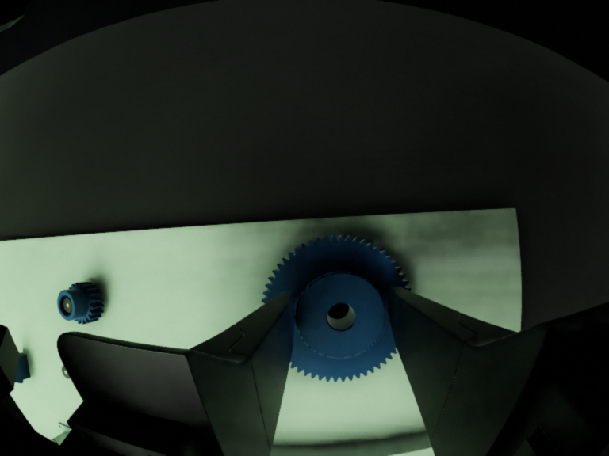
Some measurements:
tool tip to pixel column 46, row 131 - 23.7 cm
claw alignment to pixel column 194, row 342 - left by 6.6 cm, then down by 2.8 cm
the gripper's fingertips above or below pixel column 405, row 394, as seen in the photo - above
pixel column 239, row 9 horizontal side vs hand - left
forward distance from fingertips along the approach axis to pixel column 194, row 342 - 0.7 cm
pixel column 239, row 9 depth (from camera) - 15.1 cm
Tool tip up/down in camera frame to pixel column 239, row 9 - up
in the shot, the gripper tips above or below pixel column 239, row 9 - below
